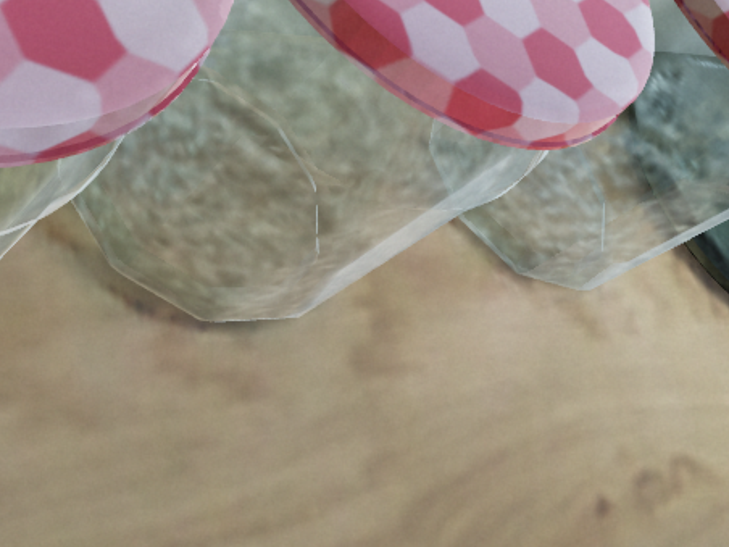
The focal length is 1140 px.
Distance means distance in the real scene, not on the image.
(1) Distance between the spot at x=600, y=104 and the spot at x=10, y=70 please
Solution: 3.9 inches
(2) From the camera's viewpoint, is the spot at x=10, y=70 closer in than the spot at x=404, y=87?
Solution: yes
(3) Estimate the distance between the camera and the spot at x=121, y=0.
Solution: 5.2 inches
